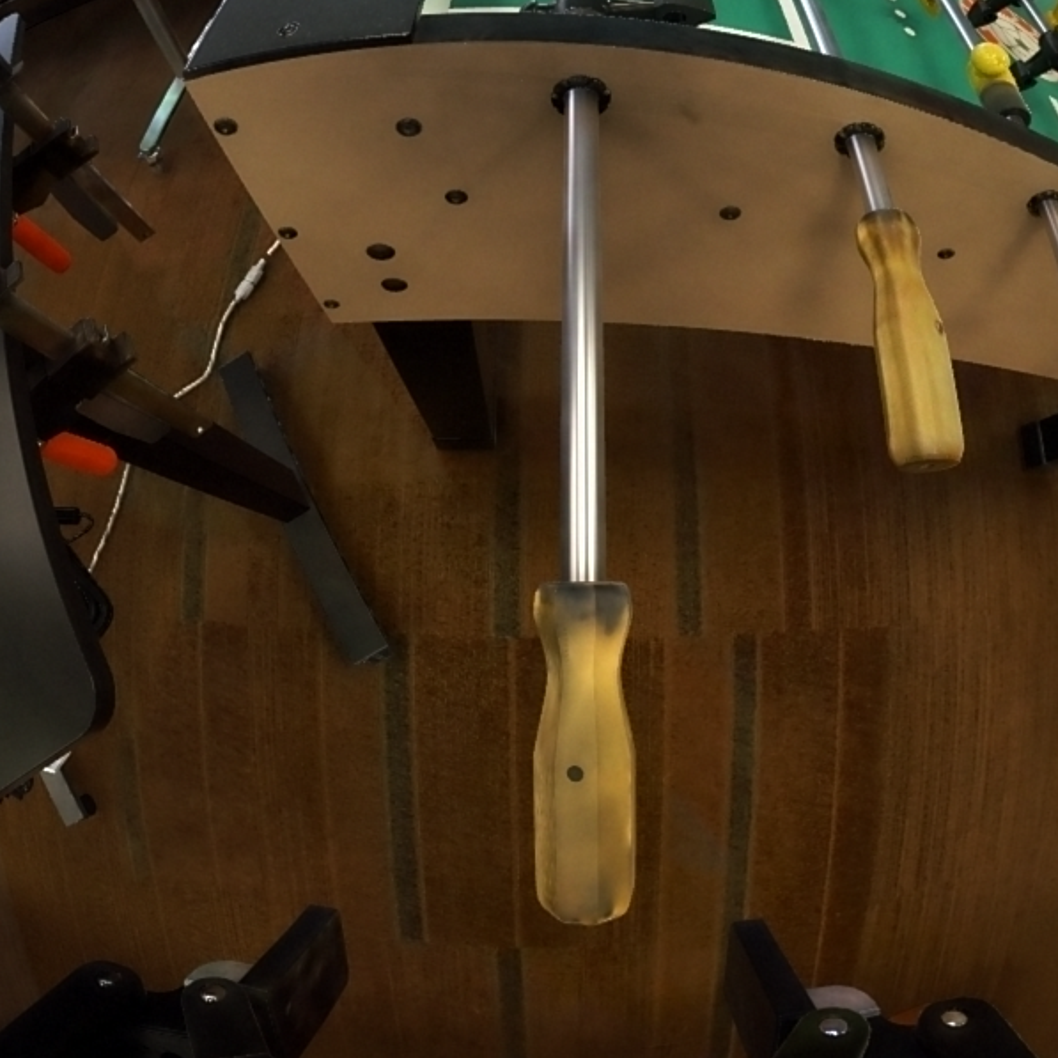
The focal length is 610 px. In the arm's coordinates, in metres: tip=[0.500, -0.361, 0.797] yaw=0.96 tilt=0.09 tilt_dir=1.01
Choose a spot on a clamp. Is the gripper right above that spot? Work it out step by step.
Clamp: pixel (117, 397)
Going straight down, the gripper lands at: (526, 649)
Gap right in the image ≈ -0.259 m
Gap up in the image ≈ 0.194 m
Image right, in the arm's axes = (cos(yaw), sin(yaw)) = (cos(0.96), sin(0.96)) = (0.574, 0.819)
Image up, in the arm's axes = (-sin(yaw), cos(yaw)) = (-0.819, 0.574)
Move = gap right * image right + gap up * image up = -0.259 * (0.574, 0.819) + 0.194 * (-0.819, 0.574) = (-0.308, -0.101) m
New position = tip + move = (0.500, -0.361) + (-0.308, -0.101) = (0.192, -0.462) m
Length of the move = sqrt((-0.308)^2 + (-0.101)^2) = 0.324 m
Lined up (within 0.02 m)? 0.324 >= 0.02, so no
